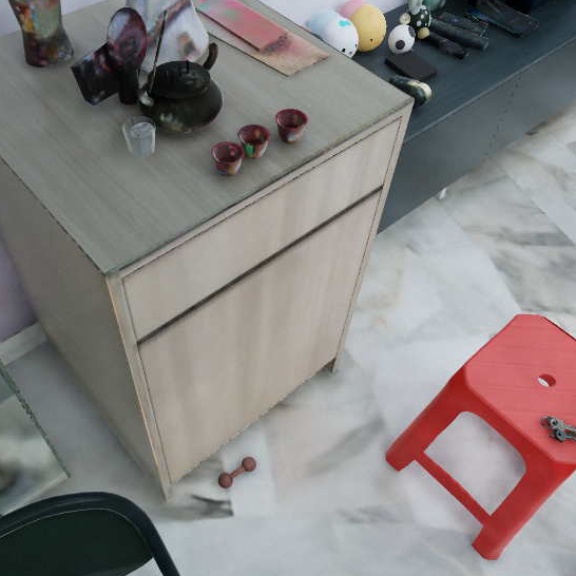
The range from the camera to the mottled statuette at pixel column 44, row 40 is 3.2 ft.
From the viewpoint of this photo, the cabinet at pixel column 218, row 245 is 2.9 ft away.
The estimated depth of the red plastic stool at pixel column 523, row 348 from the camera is 4.2 ft.
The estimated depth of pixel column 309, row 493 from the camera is 5.0 ft.
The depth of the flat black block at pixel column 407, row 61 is 5.4 ft.
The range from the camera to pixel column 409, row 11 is 5.6 ft.
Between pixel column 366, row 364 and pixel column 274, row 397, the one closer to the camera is pixel column 274, row 397.
